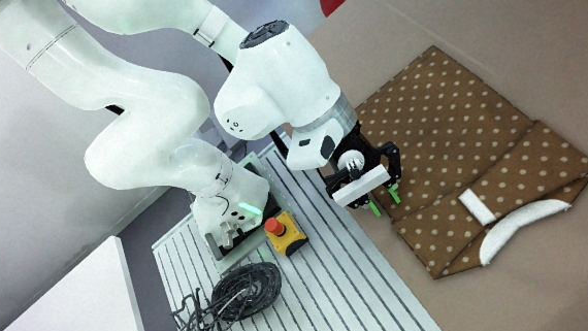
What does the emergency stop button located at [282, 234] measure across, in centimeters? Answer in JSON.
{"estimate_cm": 7.6}
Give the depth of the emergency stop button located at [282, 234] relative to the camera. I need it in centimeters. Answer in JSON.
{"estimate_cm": 83.9}
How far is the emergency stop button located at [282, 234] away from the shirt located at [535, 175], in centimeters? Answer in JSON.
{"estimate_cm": 49.7}
